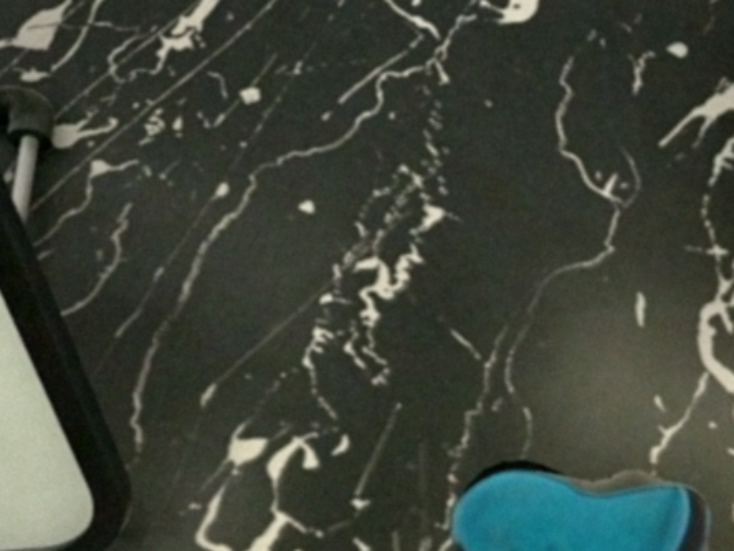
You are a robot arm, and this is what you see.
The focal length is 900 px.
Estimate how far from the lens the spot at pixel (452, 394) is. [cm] Approx. 23.6 centimeters.
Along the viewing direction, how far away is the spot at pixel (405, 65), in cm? Approx. 29.6 centimeters.
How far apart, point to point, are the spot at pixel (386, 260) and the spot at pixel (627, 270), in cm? Approx. 6.8 centimeters.
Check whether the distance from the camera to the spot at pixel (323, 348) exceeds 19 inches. No.
